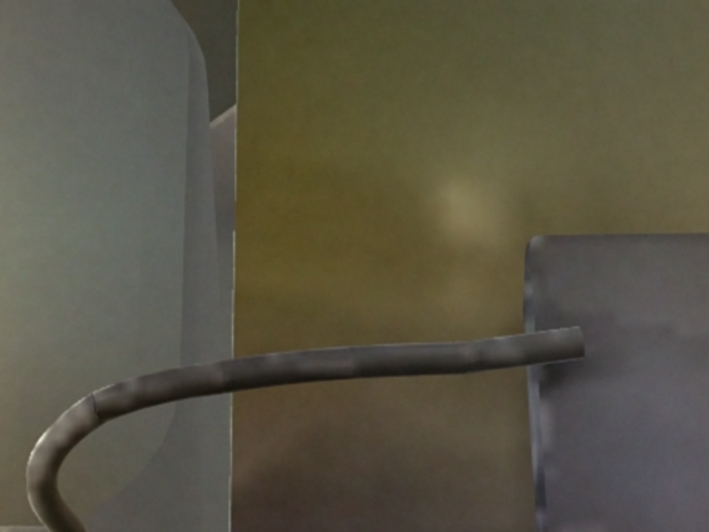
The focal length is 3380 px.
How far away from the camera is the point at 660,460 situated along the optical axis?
1019 millimetres

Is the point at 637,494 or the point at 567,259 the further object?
the point at 567,259

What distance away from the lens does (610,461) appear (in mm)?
1019

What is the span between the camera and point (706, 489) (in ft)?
3.316

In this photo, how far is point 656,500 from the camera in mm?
1008

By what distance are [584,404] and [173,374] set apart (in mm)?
126

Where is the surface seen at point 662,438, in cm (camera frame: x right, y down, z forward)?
(9.3, 5.2, 102.5)

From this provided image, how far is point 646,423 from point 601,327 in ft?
0.135

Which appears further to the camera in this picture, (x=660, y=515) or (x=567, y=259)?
(x=567, y=259)

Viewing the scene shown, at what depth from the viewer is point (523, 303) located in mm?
1099

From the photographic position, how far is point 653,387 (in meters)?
1.038

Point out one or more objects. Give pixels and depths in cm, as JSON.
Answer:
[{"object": "thin grey cord", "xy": [513, 348], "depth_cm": 103.0}]

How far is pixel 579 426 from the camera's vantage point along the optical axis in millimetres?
1028

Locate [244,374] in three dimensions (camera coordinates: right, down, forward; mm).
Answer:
(-33, 33, 1014)

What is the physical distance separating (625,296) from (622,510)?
0.284 feet

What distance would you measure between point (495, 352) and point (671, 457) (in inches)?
2.44

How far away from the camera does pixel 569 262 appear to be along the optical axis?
1075 mm
